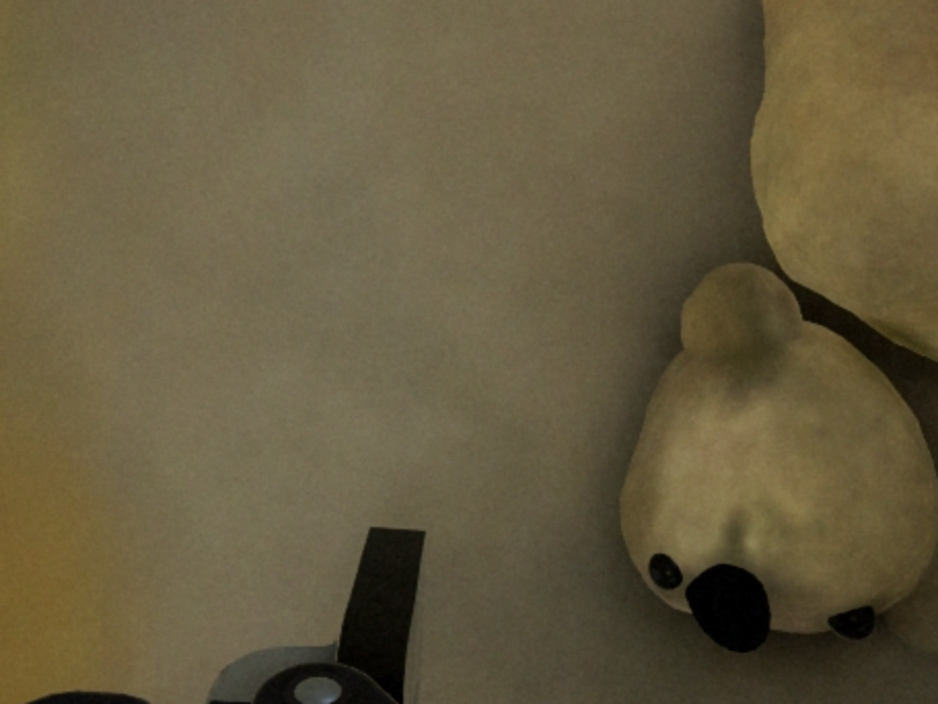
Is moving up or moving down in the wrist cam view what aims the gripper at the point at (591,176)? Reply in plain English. I'd say up.
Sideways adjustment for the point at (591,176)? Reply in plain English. Should be 0.8 cm to the left.
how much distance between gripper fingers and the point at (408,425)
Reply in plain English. That's about 8.2 cm.
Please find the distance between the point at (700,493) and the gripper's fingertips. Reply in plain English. approx 3.3 cm
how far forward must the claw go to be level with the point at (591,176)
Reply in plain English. Estimated 8.5 cm.
